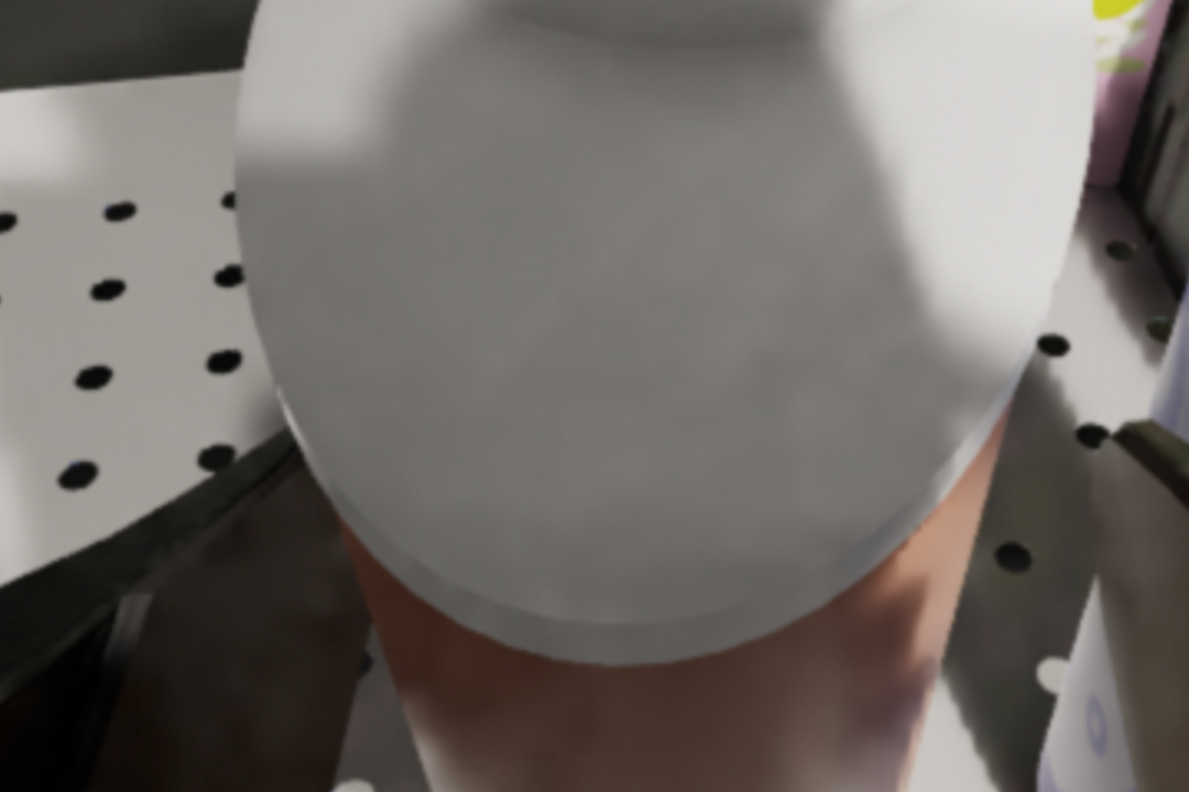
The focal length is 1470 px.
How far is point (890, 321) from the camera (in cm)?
7.0
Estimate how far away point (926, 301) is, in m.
0.071
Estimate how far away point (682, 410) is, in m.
0.064
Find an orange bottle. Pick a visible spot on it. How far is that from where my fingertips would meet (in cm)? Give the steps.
Where the fingertips would meet: pixel (738, 402), depth ≈ 13.9 cm
Orange bottle: pixel (546, 169), depth ≈ 7.5 cm
Forward = object depth − fingertip depth = 7.5 − 13.9 = -6.4 cm
Right of the fingertips ≈ -0.8 cm
Down from the fingertips ≈ -1.9 cm
Total distance = √(forward² + right² + down²) = √((-6.4)² + (-0.8)² + (-1.9)²) = 6.7 cm
